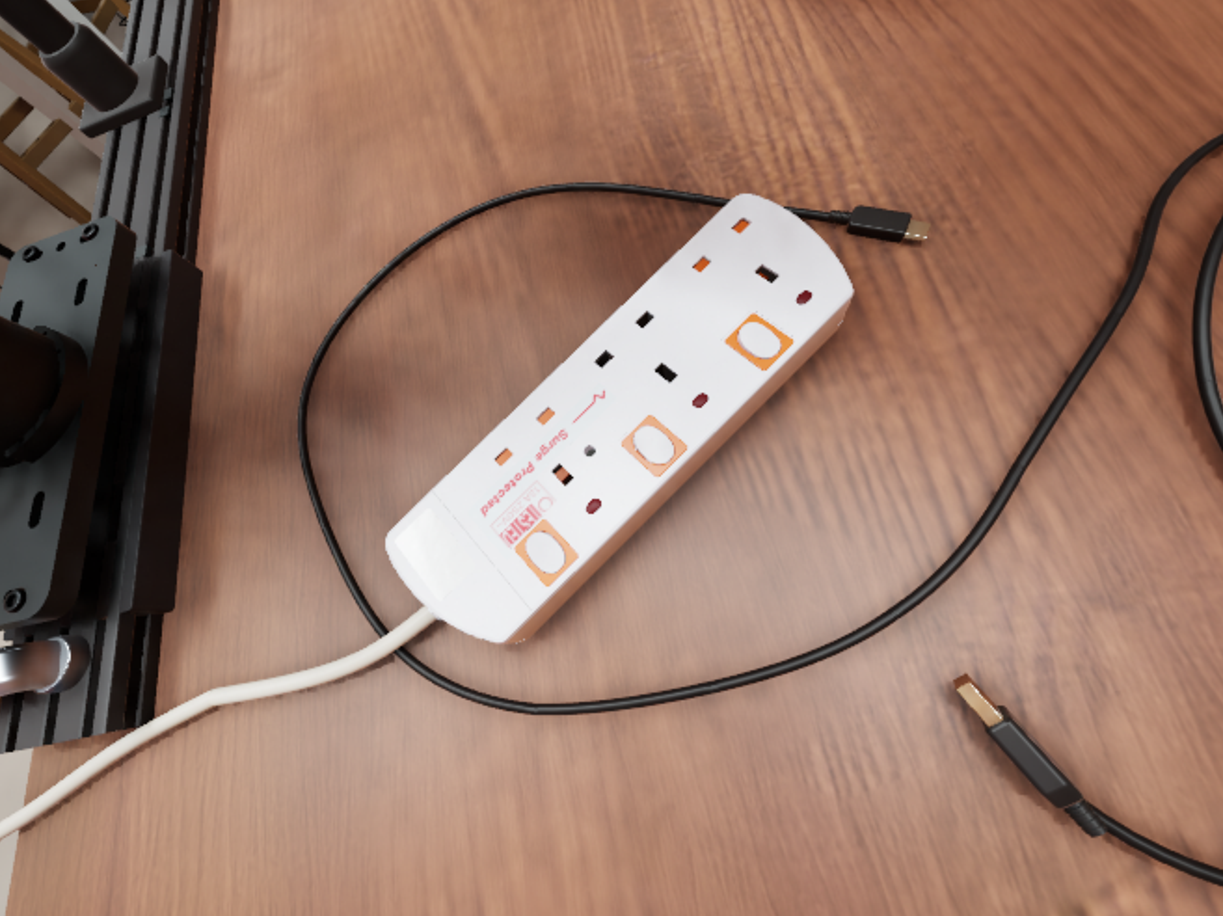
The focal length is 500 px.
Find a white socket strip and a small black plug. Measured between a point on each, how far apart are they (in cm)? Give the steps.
White socket strip: at (641, 391), depth ~ 18.6 cm
Small black plug: at (887, 222), depth ~ 20.5 cm
Difference across the image ~ 12.5 cm
Depth difference = 20.5 - 18.6 = 1.9 cm
Straight-line distance = sqrt(difference across the image**2 + depth difference**2) = sqrt(12.5**2 + 1.9**2) = 12.6 cm
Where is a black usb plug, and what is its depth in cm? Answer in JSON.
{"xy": [1039, 771], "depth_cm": 13.7}
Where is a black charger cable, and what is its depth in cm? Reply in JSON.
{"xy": [894, 615], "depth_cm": 16.6}
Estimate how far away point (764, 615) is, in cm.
17.9
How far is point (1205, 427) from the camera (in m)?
0.165
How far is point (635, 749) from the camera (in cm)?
17.6
